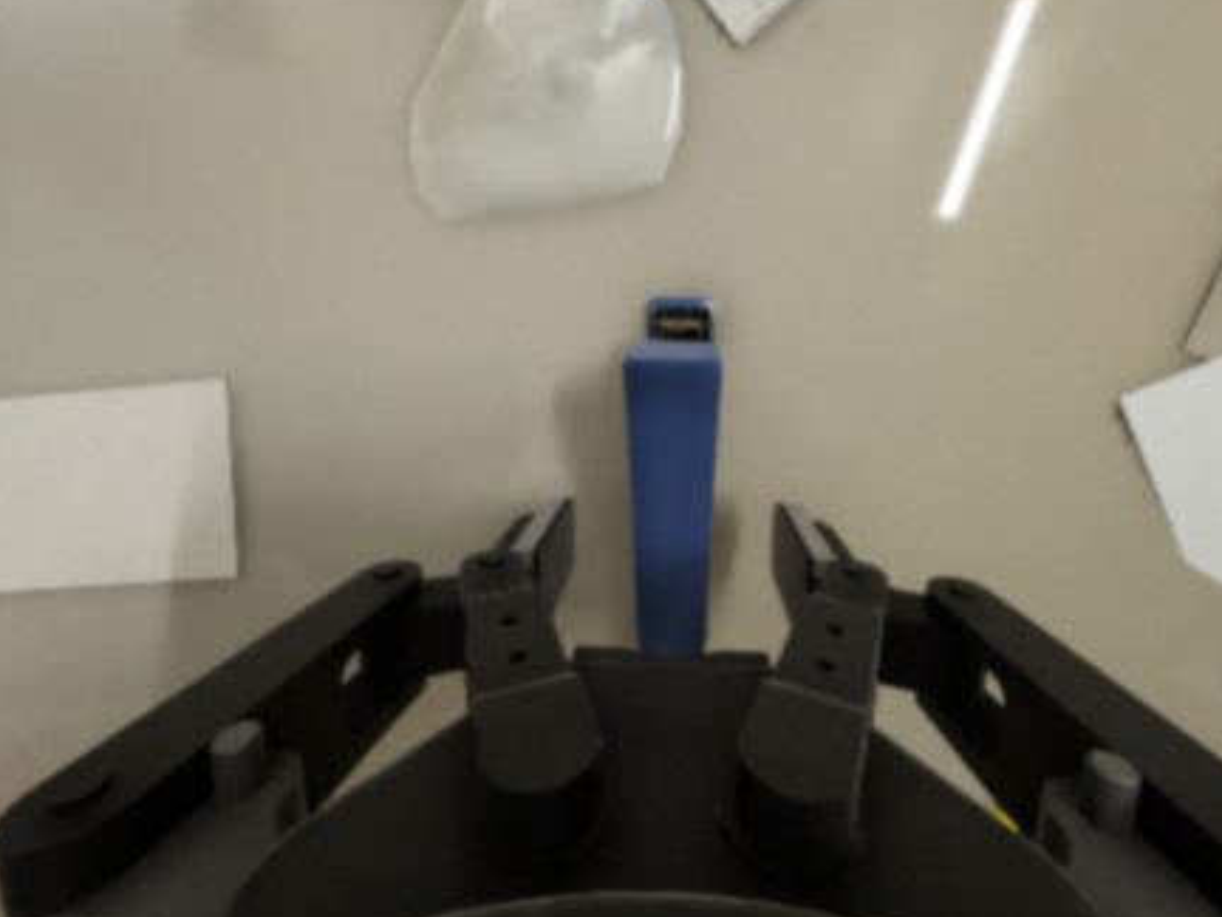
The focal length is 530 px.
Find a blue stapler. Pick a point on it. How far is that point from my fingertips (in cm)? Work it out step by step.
Where the fingertips would meet: pixel (673, 540), depth ≈ 15.1 cm
Blue stapler: pixel (674, 434), depth ≈ 12.4 cm
Forward = object depth - fingertip depth = 12.4 - 15.1 = -2.7 cm
Right of the fingertips ≈ 0.0 cm
Down from the fingertips ≈ -3.1 cm
Total distance = √(forward² + right² + down²) = √((-2.7)² + 0.0² + (-3.1)²) = 4.1 cm
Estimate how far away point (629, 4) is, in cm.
14.8
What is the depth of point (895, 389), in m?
0.17
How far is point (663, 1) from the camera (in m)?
0.15
